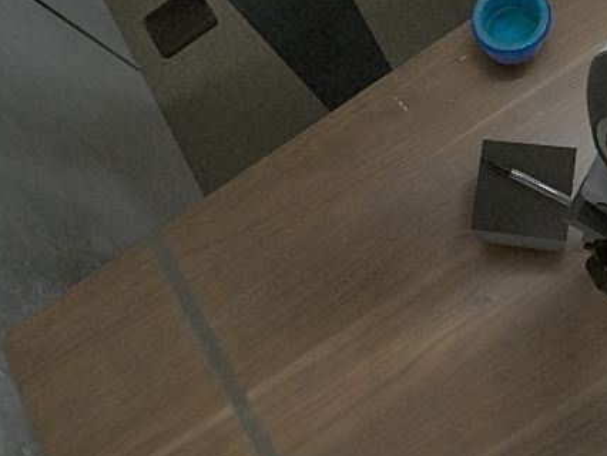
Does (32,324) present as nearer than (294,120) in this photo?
Yes

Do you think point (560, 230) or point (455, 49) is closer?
point (560, 230)

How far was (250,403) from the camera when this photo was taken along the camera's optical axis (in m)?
0.747

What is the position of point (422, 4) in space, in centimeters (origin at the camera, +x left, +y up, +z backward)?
(-30.1, 56.5, -169.2)

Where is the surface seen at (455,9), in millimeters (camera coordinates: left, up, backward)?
(-379, 547, -1661)

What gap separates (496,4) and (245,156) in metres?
1.141

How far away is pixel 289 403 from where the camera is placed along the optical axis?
0.732 meters

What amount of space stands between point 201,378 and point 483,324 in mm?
308

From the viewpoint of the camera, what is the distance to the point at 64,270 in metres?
1.063

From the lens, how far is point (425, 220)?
0.715 meters

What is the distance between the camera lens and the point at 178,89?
1.884m

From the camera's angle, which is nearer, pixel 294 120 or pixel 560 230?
pixel 560 230

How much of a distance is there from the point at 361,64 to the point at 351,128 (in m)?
0.458

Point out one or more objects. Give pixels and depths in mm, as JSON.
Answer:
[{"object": "black box", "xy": [506, 213], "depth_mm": 613}, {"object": "blue bowl", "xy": [513, 40], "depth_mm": 709}]

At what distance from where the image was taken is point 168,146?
1778mm

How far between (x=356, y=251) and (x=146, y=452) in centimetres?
31.0

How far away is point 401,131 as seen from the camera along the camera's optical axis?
2.429 ft

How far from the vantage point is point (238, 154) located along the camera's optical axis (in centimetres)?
179.2
